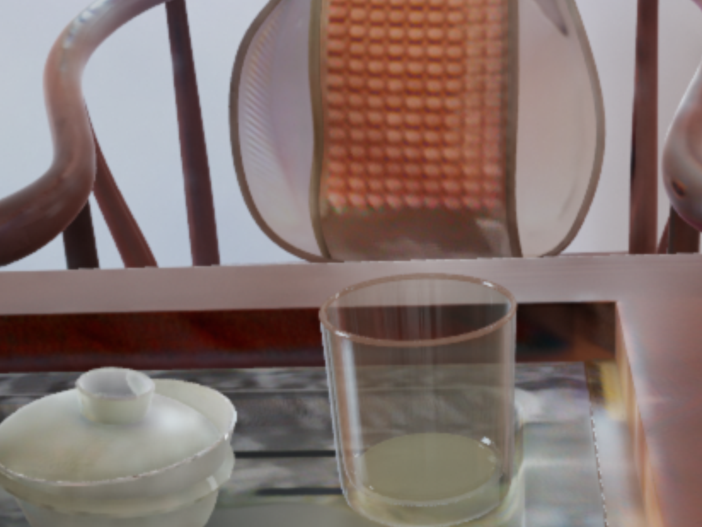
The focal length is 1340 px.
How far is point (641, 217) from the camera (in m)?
1.531
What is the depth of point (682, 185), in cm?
103.2
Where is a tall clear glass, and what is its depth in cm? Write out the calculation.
Pixel: (385, 374)
Edge pixels: (330, 400), (514, 400)
Apparent size = 514 - 330 = 184 px
True size ≈ 7.3 cm
Depth = focal length * true size / apparent size = 1340 * 7.3 / 184 = 53.2 cm
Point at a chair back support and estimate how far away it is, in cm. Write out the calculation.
Pixel: (339, 111)
Edge pixels: (230, 76), (599, 76)
Apparent size = 599 - 230 = 369 px
True size ≈ 39.5 cm
Depth = focal length * true size / apparent size = 1340 * 39.5 / 369 = 143.4 cm
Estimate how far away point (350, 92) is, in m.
1.458
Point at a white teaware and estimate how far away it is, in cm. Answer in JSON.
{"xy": [142, 422], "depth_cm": 50.1}
